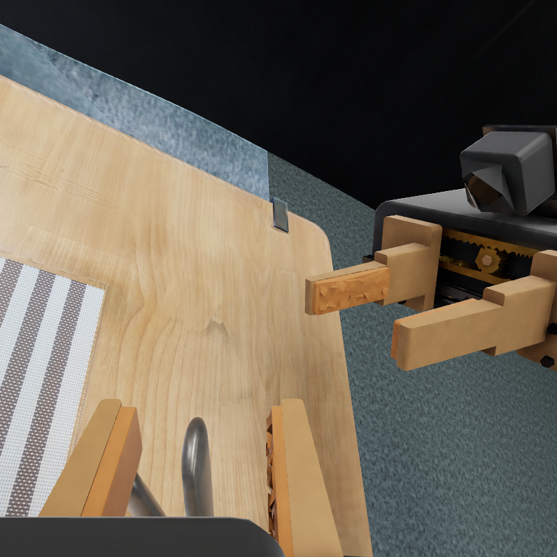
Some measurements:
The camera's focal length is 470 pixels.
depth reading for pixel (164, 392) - 1.1 ft
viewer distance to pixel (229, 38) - 4.7 ft
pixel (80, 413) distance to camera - 1.0 ft
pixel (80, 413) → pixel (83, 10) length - 4.4 ft
